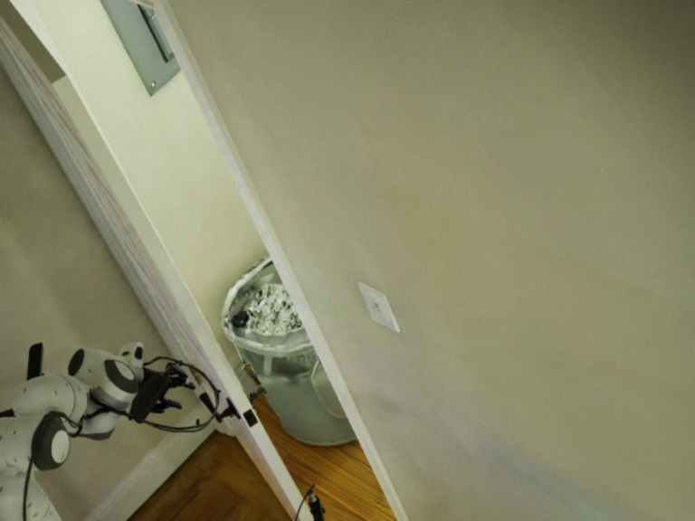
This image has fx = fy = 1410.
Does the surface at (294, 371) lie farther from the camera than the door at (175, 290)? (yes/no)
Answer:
yes
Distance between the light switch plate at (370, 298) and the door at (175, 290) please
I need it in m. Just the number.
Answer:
0.46
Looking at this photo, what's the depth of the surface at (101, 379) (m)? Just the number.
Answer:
3.26
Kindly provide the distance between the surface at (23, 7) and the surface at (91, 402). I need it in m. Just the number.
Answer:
1.03
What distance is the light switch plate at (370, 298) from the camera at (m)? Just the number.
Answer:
3.06
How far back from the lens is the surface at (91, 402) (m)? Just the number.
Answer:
3.27
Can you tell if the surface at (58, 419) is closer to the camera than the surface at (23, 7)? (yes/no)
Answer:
yes
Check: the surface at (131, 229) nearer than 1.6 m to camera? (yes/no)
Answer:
no
